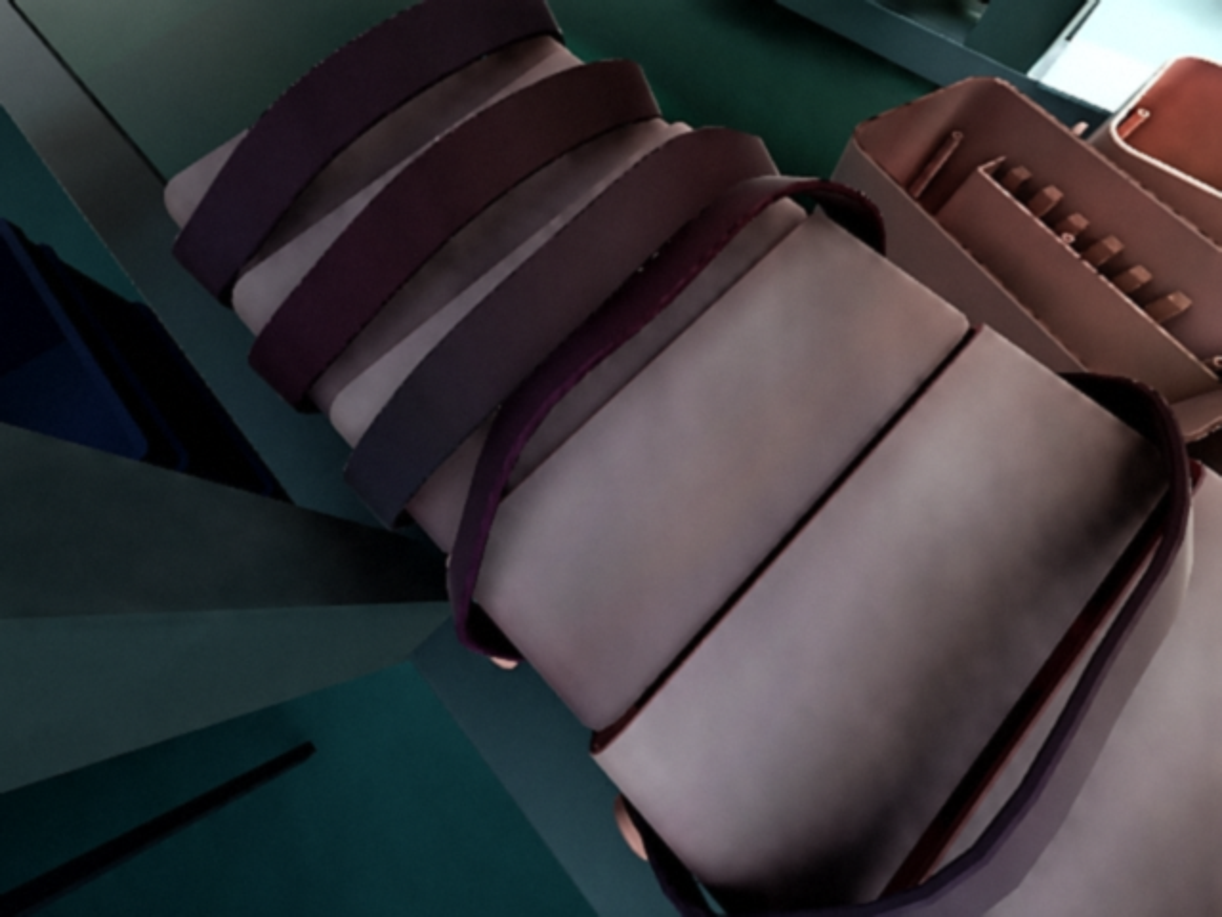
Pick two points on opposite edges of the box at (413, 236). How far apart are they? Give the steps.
True size ≈ 15.4 cm
Edge pixels: (256, 373), (619, 59)
Apparent size = √((619 − 256)² + (373 − 59)²) = 480 px
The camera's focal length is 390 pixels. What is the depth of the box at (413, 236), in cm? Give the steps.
Depth = focal length × true size / apparent size = 390 × 15.4 / 480 = 12.5 cm
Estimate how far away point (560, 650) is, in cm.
9.6
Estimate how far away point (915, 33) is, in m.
0.262
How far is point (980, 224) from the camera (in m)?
0.194
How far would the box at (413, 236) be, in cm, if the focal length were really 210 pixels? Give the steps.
Depth = focal length × true size / apparent size = 210 × 15.4 / 480 = 6.7 cm
